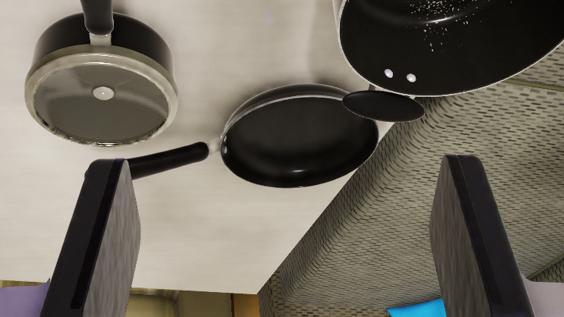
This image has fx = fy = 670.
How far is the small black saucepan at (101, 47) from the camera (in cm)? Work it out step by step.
Physical size: about 13.4 cm
Endpoints: (36, 43), (171, 52)
Apparent size = sqrt((171 - 36)^2 + (52 - 43)^2) = 135 px
Depth = focal length * physical size / apparent size = 670 * 13.4 / 135 = 66.5 cm
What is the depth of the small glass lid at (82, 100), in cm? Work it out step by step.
Physical size: about 15.1 cm
Endpoints: (24, 100), (176, 100)
Apparent size = 176 - 24 = 152 px
Depth = focal length * physical size / apparent size = 670 * 15.1 / 152 = 66.6 cm
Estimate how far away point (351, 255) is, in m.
1.331
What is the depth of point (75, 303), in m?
0.094
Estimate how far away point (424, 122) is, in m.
1.005
